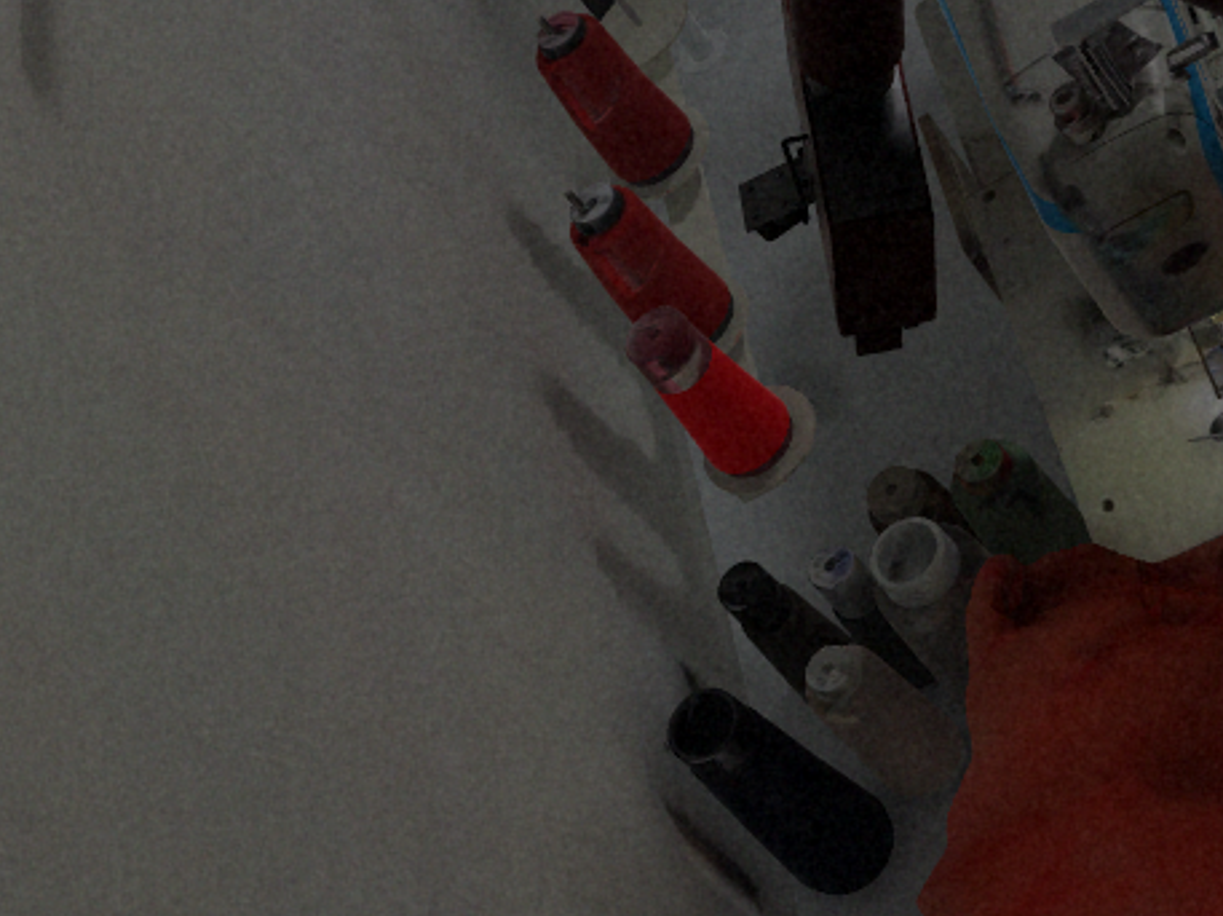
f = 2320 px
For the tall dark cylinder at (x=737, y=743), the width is 0.2 ft.
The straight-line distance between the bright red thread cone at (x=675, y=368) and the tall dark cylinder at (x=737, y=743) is 0.7 ft.
